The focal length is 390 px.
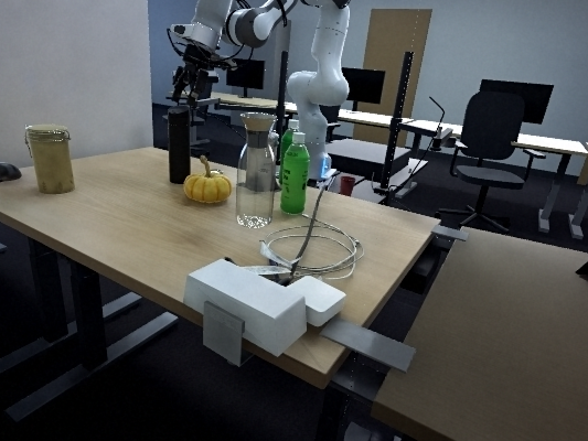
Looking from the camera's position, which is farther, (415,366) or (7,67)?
(7,67)

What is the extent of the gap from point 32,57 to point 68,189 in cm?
48.1

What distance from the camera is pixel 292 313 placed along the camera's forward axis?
0.54 m

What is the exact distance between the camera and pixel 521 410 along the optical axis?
0.48 m

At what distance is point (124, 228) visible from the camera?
0.85m

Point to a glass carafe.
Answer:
[262, 159]

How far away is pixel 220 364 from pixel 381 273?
3.605 feet

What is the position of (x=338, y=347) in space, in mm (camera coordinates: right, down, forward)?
(62, 180, 555)

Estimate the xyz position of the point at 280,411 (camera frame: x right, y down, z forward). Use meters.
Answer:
(-0.049, 0.705, 1.436)

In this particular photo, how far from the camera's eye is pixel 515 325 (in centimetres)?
65.1

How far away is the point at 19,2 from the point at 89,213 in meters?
0.71

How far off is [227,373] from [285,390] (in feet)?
0.81

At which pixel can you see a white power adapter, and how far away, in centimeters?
(316, 296), 60.3 centimeters

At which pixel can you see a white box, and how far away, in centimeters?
(239, 304), 53.9 centimeters

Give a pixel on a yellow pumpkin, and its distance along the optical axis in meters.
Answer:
(195,190), 1.013 meters

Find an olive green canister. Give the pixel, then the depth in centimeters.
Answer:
(52, 147), 96.4 centimeters

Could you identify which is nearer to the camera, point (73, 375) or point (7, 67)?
point (7, 67)

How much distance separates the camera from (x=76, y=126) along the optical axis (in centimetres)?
134.6

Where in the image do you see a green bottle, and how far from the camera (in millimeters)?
(297, 150), 969 millimeters

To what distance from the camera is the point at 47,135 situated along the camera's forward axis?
95.0 centimetres

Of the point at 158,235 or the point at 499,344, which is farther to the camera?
the point at 158,235

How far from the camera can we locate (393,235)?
37.89 inches

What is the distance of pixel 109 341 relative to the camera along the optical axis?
5.522ft
